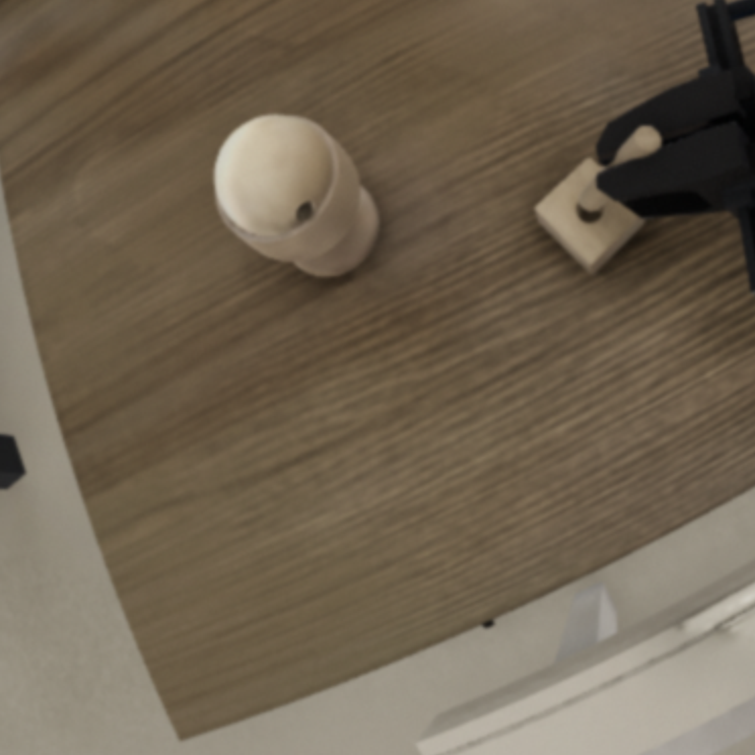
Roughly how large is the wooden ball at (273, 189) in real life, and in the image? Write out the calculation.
Actual size ≈ 3.9 cm
Edge pixels: (273, 116), (273, 234)
Apparent size = 234 - 116 = 118 px
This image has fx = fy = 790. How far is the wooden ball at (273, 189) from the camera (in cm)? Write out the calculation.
Distance from the camera = focal length * actual size / apparent size = 790 * 3.9 / 118 = 26.1 cm
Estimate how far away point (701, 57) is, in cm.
30.8
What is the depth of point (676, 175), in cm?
22.4
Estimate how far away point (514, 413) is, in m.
0.28
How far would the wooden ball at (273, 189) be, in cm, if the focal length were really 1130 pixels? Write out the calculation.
Distance from the camera = focal length * actual size / apparent size = 1130 * 3.9 / 118 = 37.3 cm
